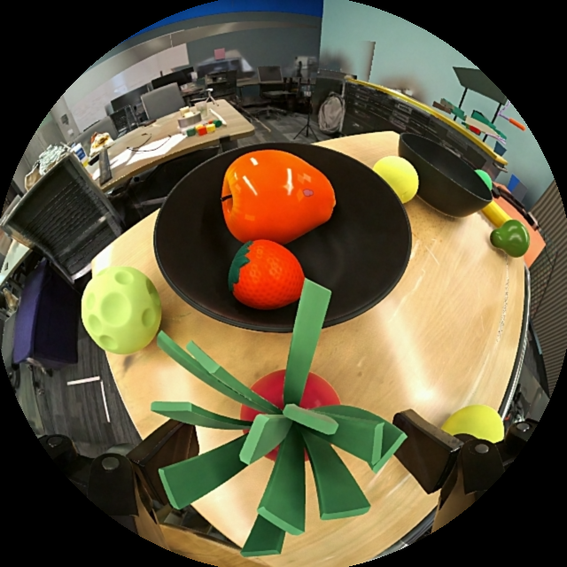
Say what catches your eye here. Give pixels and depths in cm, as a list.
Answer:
- red toy strawberry [267,289]: 11.3 cm
- black bowl [442,167]: 24.0 cm
- green toy pear [505,234]: 16.7 cm
- pale green dimpled ball [120,300]: 9.3 cm
- red radish toy [286,407]: 2.4 cm
- orange-red toy apple [255,210]: 11.7 cm

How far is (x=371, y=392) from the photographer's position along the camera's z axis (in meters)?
0.12

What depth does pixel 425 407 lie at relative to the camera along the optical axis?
110mm

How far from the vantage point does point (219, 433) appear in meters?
0.11

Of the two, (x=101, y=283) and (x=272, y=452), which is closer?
(x=272, y=452)

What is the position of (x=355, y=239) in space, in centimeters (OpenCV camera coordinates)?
(6.3, -3.8, 16.4)

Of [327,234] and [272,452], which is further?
[327,234]

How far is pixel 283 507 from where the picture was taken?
1.5cm

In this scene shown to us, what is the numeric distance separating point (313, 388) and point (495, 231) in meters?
0.36

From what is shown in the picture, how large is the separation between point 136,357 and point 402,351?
8.56 inches

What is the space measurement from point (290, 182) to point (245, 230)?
43mm

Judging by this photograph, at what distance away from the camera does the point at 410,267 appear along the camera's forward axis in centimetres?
17.1

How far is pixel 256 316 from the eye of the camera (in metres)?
0.13

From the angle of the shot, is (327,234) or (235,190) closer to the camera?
(235,190)

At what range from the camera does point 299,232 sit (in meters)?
0.14

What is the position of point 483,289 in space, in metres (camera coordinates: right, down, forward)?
(0.247, 0.007, 0.160)

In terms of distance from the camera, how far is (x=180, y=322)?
144 mm

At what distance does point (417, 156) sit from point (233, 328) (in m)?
0.28
